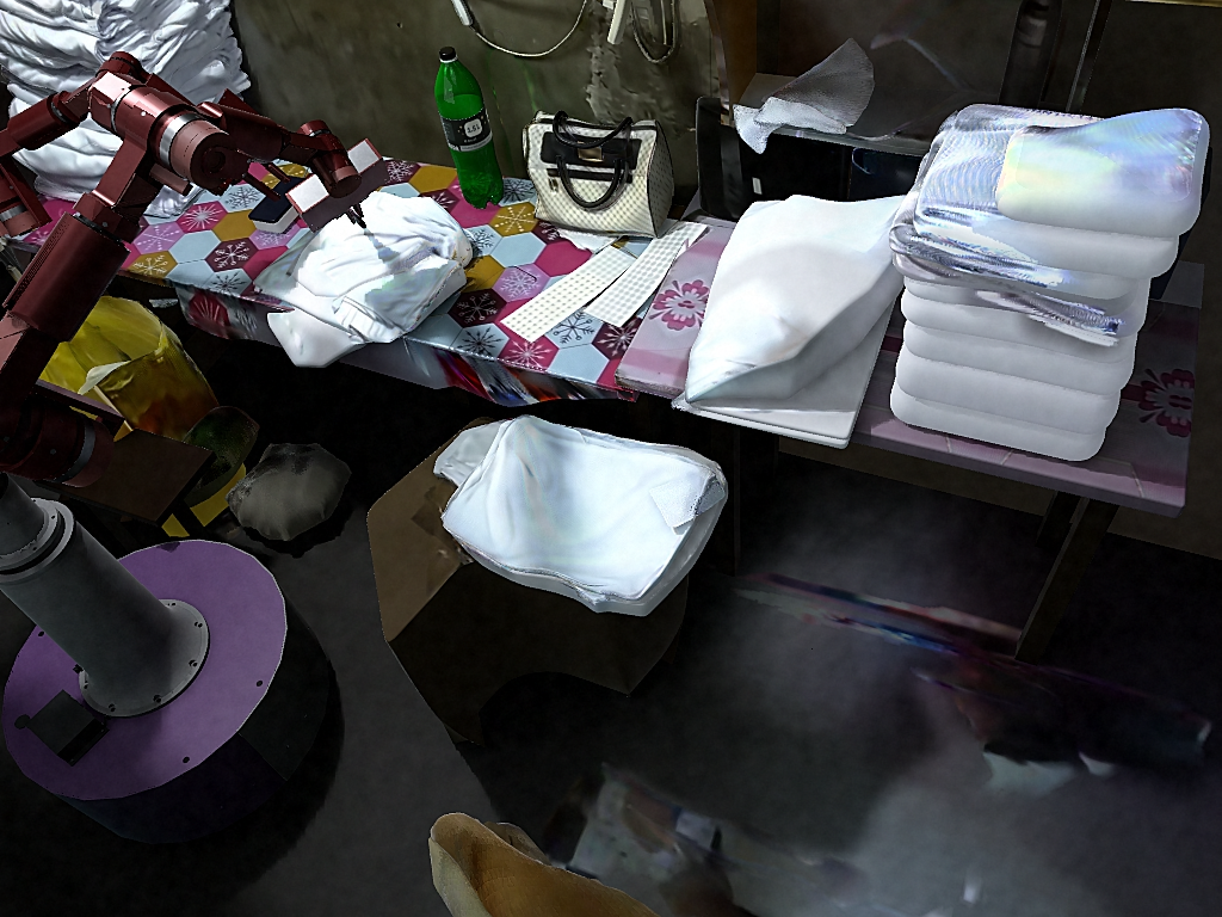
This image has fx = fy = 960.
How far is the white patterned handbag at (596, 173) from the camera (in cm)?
184.9
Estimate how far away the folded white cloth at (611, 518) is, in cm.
166.5
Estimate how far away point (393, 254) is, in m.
1.77
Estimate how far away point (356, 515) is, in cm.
244.7
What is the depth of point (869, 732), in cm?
195.0
